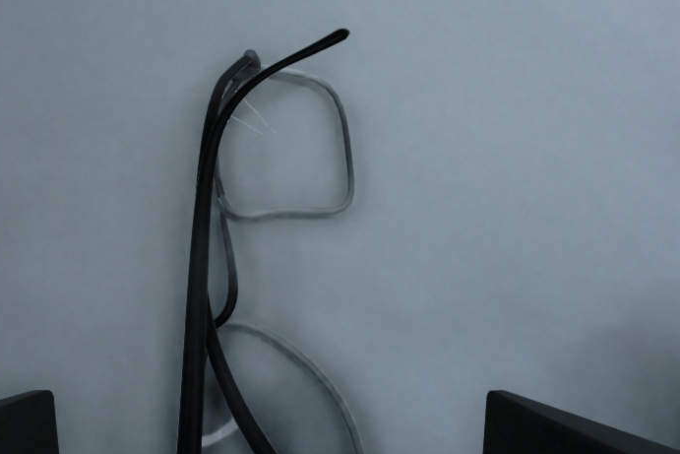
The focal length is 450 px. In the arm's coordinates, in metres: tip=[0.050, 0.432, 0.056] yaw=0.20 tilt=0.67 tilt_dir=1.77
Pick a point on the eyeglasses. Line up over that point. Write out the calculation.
Eyeglasses: at (245, 386)
Where the gripper would land: (280, 433)
Gap right in the picture ≈ -0.009 m
Gap up in the picture ≈ 0.010 m
Picture right, in the arm's axes = (cos(yaw), sin(yaw)) = (cos(0.20), sin(0.20)) = (0.980, 0.199)
Picture up, in the arm's axes = (-sin(yaw), cos(yaw)) = (-0.199, 0.980)
Move = gap right × picture right + gap up × picture up = -0.009 × (0.980, 0.199) + 0.010 × (-0.199, 0.980) = (-0.011, 0.008) m
Goal = tip + move = (0.050, 0.432) + (-0.011, 0.008) = (0.039, 0.440) m
Distance to move = √((-0.011)² + 0.008²) = 0.014 m
Already lined up (within 0.02 m)? 0.014 < 0.02, so yes
